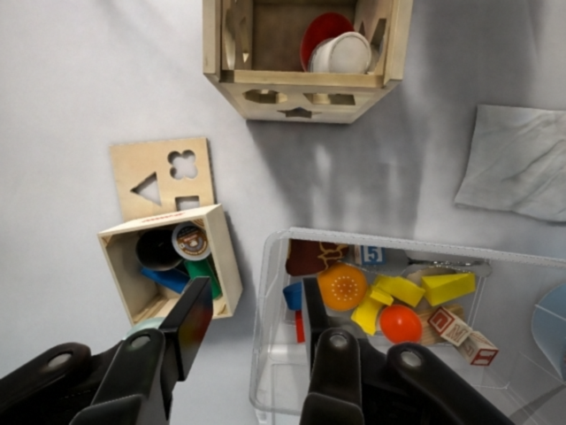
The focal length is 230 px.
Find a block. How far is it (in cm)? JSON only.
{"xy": [452, 323], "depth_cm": 29.0}
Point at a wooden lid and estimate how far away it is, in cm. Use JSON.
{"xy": [129, 167], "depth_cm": 31.3}
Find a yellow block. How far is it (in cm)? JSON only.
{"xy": [387, 284], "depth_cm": 31.3}
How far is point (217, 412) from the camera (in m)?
0.383
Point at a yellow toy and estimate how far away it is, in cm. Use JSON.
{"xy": [451, 289], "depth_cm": 30.0}
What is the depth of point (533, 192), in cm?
29.9
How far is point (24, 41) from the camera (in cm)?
29.6
